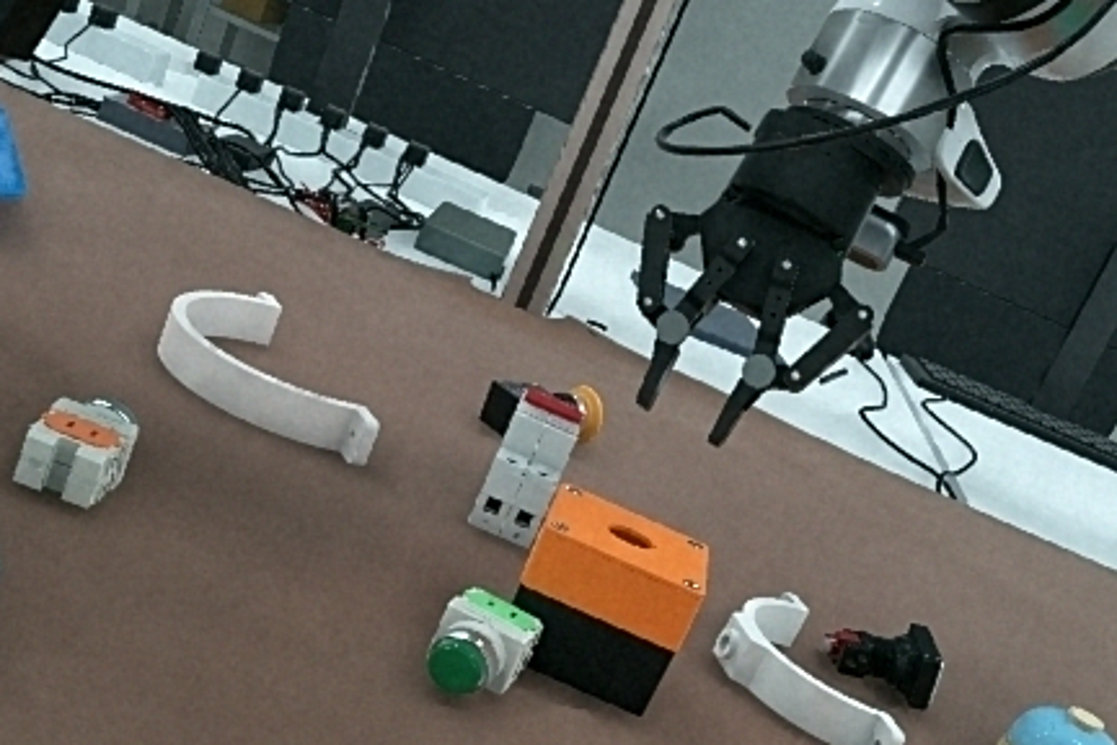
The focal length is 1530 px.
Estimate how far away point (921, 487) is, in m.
1.384
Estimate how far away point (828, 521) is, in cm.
114.6
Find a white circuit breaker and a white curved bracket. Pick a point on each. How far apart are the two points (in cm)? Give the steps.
White circuit breaker: at (549, 425), depth ≈ 82.6 cm
White curved bracket: at (854, 728), depth ≈ 75.1 cm
Offset across the image ≈ 21.3 cm
Depth offset = 82.6 − 75.1 = 7.5 cm
Straight-line distance = √(offset across the image² + depth offset²) = √(21.3² + 7.5²) = 22.6 cm
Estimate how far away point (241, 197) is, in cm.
133.4
